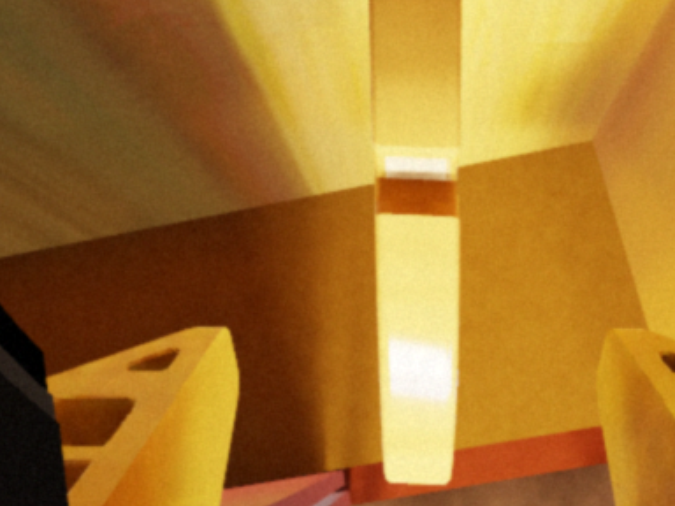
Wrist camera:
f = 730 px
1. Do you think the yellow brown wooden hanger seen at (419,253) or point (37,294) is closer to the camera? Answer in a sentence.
Of the yellow brown wooden hanger seen at (419,253) and point (37,294), the camera is closer to the yellow brown wooden hanger seen at (419,253).
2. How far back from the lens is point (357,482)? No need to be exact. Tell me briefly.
The depth of point (357,482) is 5 ft.
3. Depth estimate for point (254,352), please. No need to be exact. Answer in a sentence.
Relative to the camera, point (254,352) sits at a depth of 4 ft.
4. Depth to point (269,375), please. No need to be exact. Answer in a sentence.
The distance from the camera to point (269,375) comes out to 4 ft.
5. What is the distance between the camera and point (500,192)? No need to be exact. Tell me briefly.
Point (500,192) sits 4 ft from the camera.
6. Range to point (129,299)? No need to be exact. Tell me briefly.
The camera is separated from point (129,299) by 4 ft.
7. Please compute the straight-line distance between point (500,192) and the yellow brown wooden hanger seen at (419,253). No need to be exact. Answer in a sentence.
The distance separating point (500,192) and the yellow brown wooden hanger seen at (419,253) is roughly 4 ft.
